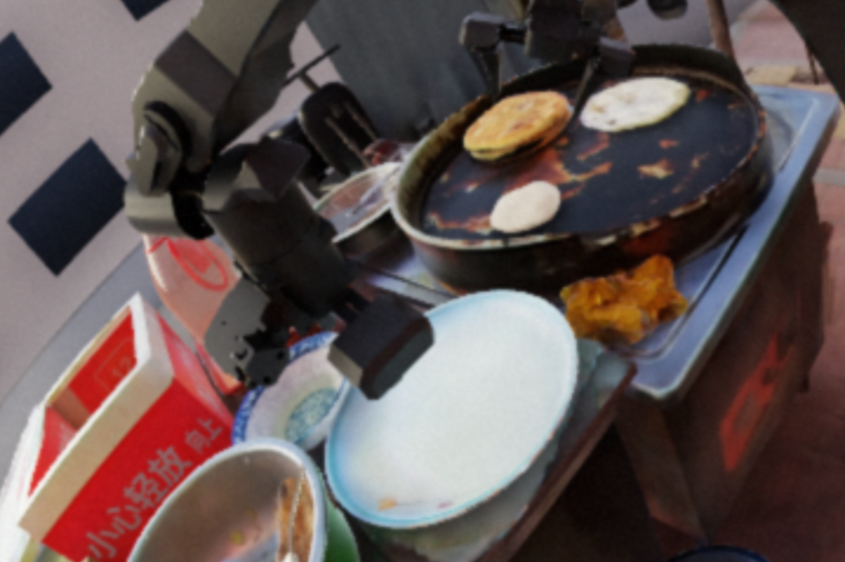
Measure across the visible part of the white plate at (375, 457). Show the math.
Physical size ~ 25.7 cm
Edge pixels: (349, 512), (558, 310)
Size in the image = sqrt((558 - 349)**2 + (512 - 310)**2) = 291 px
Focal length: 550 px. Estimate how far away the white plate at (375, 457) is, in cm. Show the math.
Depth = focal length * physical size / size in the image = 550 * 25.7 / 291 = 48.6 cm
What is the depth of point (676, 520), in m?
0.86
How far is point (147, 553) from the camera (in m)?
0.44
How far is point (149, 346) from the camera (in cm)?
55.8
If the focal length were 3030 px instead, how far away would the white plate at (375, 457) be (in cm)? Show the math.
Depth = focal length * physical size / size in the image = 3030 * 25.7 / 291 = 267.6 cm
